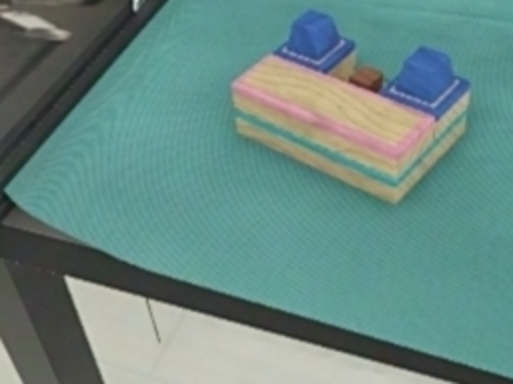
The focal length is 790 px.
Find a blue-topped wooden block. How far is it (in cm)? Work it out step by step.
Position in the image: (315, 35)
Edge pixels: (309, 69), (330, 16)
Apparent size = sqrt((330 - 309)^2 + (69 - 16)^2) = 57 px
True size: about 2.8 cm
Depth = focal length * true size / apparent size = 790 * 2.8 / 57 = 38.8 cm
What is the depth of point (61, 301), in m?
0.646
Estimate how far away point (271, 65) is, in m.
0.398
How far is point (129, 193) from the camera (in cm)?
39.1
